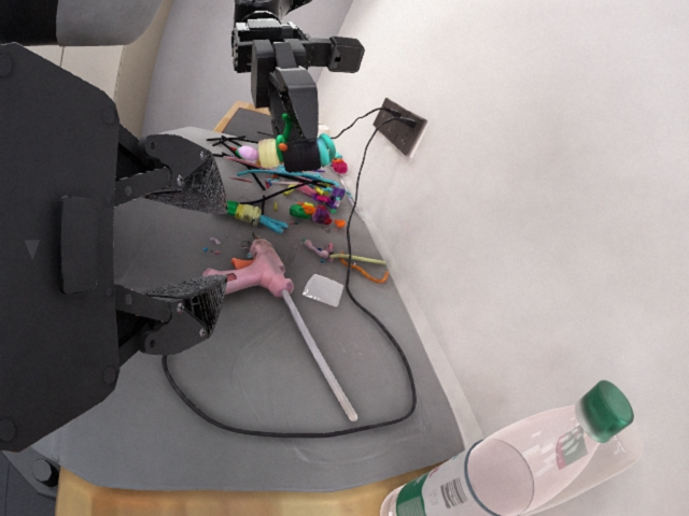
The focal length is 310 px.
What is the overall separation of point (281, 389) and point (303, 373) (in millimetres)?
32

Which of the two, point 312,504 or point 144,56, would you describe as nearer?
point 312,504

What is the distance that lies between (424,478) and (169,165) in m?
0.266

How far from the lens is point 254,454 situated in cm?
21.8

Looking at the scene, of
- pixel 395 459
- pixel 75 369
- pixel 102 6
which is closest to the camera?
pixel 75 369

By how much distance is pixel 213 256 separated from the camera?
39.3 centimetres

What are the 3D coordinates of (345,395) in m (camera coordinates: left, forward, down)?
(-0.001, 0.301, 0.143)

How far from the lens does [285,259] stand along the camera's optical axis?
1.484ft

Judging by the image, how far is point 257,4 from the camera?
344 mm

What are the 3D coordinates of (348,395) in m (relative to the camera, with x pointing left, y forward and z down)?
(-0.004, 0.303, 0.144)

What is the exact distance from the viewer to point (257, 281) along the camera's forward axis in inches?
14.44

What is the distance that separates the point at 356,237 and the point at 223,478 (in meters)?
0.499

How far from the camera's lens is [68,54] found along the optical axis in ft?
2.873

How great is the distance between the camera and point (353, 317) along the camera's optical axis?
0.410 metres

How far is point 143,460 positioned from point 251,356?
152 mm

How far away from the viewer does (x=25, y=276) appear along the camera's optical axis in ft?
0.121

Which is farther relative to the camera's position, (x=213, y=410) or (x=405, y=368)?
(x=405, y=368)
